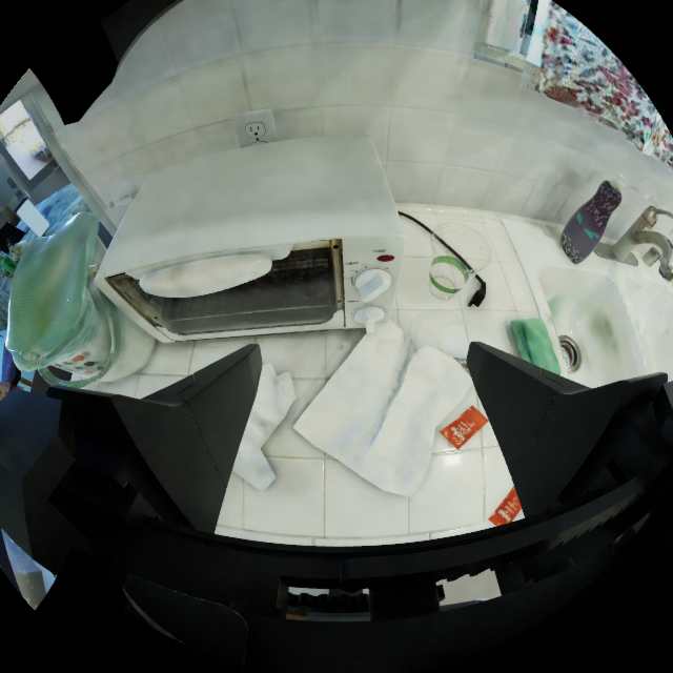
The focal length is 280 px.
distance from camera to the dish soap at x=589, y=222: 38.6 centimeters
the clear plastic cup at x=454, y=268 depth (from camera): 34.3 centimeters
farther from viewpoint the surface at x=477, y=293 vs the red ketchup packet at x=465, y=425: The surface at x=477, y=293
